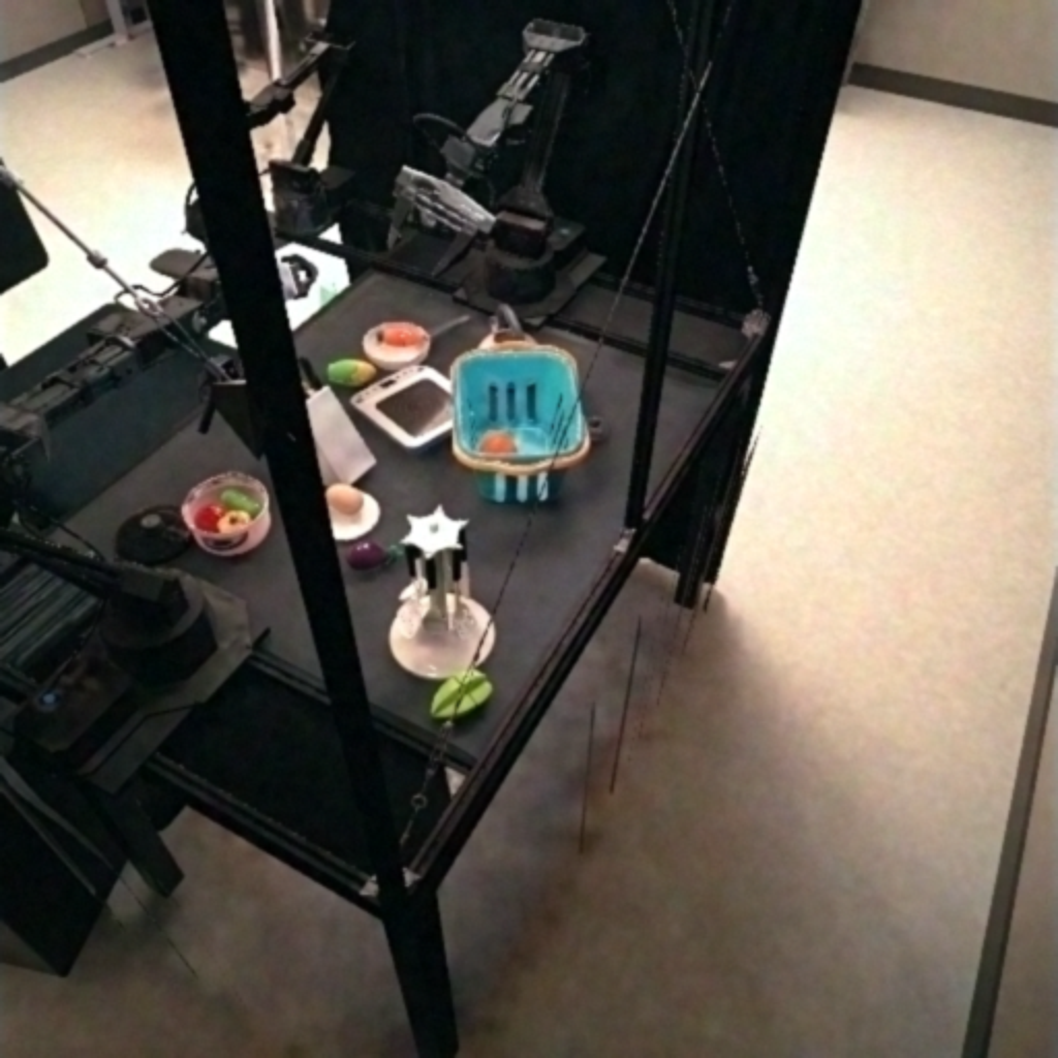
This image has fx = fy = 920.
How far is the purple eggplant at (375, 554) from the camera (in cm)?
127.5
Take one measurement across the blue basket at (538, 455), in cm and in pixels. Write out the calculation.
Physical size ≈ 26.0 cm
Edges: (516, 341), (523, 503)
Size in pixels = √((523 - 516)² + (503 - 341)²) = 162 px
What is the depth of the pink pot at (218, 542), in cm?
127.9
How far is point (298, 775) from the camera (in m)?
1.080
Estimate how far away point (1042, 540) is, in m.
2.392
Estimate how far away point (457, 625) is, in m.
1.204
